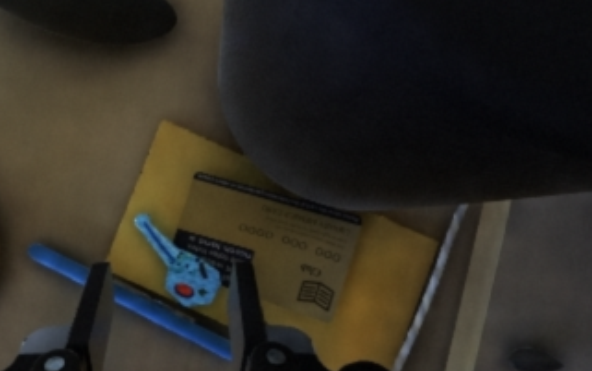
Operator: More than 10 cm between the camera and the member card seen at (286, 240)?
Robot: yes
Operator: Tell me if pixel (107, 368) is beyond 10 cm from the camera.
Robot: yes
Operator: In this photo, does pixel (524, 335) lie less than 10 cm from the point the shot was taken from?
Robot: no
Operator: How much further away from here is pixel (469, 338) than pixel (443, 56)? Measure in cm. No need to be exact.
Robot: It's 15 cm deeper.
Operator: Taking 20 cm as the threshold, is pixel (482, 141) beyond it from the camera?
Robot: no
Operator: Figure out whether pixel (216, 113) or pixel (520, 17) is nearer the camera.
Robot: Pixel (520, 17).
